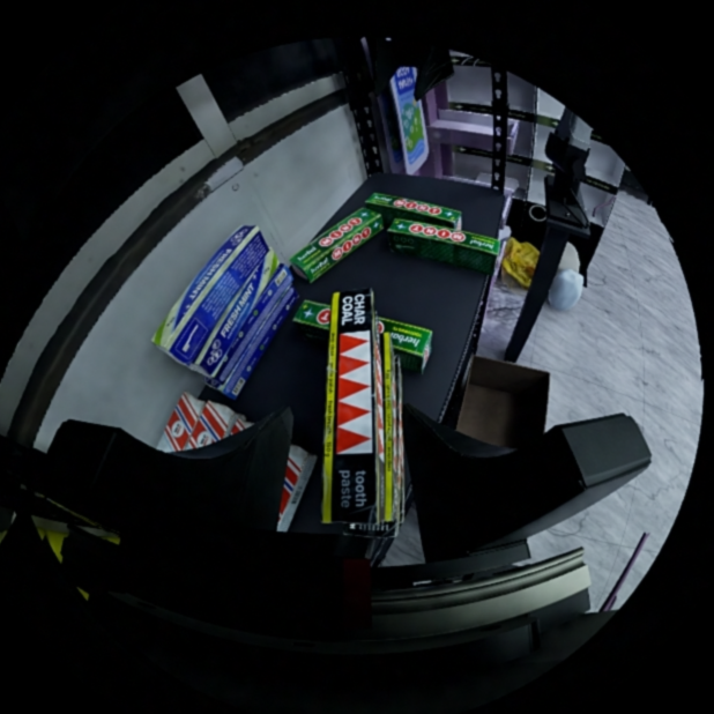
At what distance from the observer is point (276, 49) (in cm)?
29.6

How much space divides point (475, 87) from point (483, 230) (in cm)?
109.5

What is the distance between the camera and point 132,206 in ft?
0.800

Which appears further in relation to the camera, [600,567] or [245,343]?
[600,567]

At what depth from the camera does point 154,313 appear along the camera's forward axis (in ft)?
1.064

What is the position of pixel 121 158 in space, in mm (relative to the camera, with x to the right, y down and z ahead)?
(-282, -239, 210)

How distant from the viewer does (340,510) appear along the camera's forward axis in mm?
162

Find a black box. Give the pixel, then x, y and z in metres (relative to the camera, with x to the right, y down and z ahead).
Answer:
(359, 361), at (0.002, 0.003, 0.211)

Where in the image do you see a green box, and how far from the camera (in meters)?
(417, 246), 0.449 meters

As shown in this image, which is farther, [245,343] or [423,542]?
[245,343]

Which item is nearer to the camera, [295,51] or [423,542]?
[423,542]

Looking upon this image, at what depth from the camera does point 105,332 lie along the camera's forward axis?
265mm

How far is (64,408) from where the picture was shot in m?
0.224

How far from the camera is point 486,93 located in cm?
84.3

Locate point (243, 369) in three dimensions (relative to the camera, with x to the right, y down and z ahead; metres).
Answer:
(-0.165, 0.018, 0.401)

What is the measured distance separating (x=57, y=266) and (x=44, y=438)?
0.207 meters

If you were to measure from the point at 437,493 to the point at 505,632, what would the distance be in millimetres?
74

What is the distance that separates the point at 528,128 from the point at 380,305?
131.8cm

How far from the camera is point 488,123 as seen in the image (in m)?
0.706
